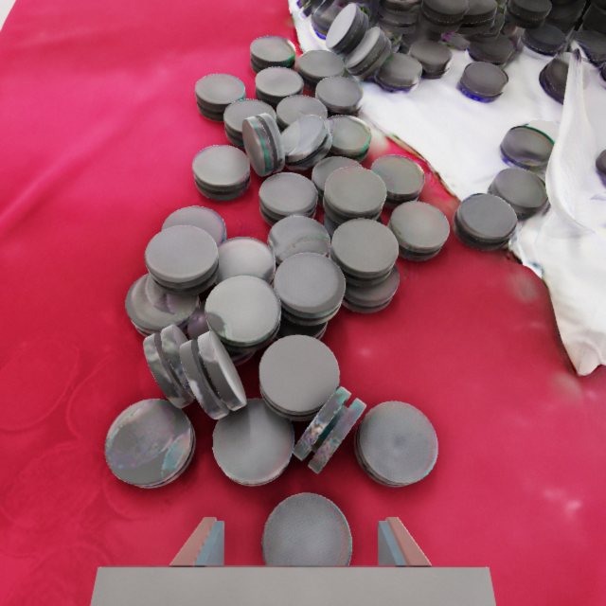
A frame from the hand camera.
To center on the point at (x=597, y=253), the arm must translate right.
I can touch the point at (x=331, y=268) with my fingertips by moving 1.4 cm to the right, 10.4 cm up and 4.2 cm forward.
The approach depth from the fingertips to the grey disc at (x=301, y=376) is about 2.0 cm.
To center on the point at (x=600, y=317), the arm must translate right.
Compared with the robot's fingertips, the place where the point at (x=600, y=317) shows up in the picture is higher.
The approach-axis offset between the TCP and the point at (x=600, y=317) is 4.7 cm.
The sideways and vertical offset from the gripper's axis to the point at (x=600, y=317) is 14.2 cm to the right and 8.2 cm up.
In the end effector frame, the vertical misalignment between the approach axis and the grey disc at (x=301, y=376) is 5.6 cm up.
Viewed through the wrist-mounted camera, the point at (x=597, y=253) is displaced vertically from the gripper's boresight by 11.4 cm up.
